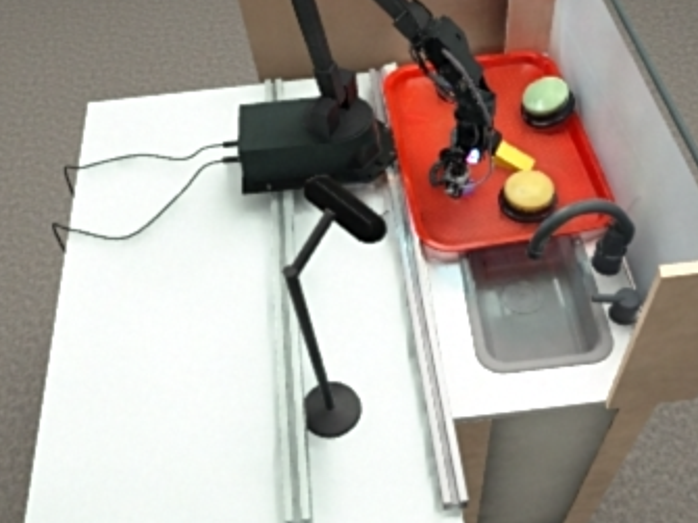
How far off is the yellow button @ (528, 186) from the spot at pixel (578, 338)? Tell me briefly. Around 9.2 in, point to point.
From the viewpoint of this shot, is the spot at pixel (223, 188) under 80 in away? Yes or no? yes
does the yellow button @ (528, 186) sit further than 20 in away from the lens
Yes or no? yes
Determine the distance from the spot at pixel (519, 355) to the spot at pixel (223, 188). Tell me briefly. Roughly 21.4 in in a straight line.
Depth check: which is nearer the camera, the spot at pixel (549, 274) or the spot at pixel (453, 457)? Answer in a sentence. That's the spot at pixel (453, 457).
What's the camera's distance to the spot at pixel (578, 338)? Tell me briefly. Around 39.3 in.
What's the depth of the spot at pixel (280, 413) in this frame? Answer in a sentence. I'd estimate 35.6 in.
